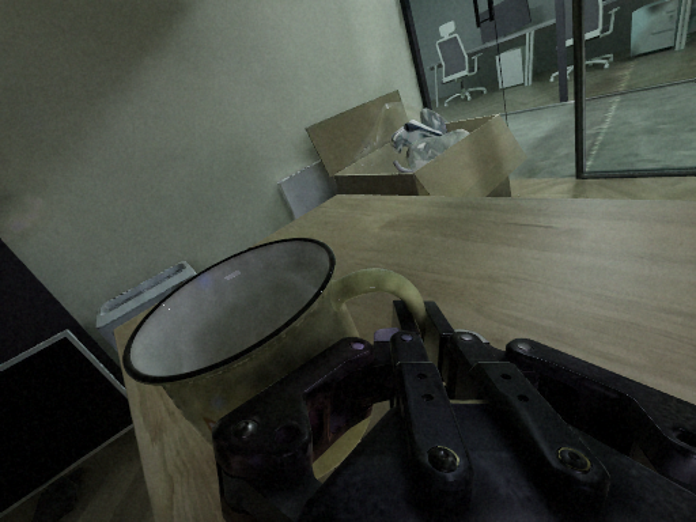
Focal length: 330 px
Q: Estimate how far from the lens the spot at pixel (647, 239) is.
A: About 0.301 m.
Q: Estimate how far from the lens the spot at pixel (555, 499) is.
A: About 0.063 m.
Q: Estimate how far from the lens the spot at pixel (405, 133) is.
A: About 1.670 m.
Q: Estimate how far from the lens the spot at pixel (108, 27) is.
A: About 1.221 m.
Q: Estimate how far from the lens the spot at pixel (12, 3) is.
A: About 1.066 m.
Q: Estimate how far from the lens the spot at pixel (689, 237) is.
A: About 0.286 m.
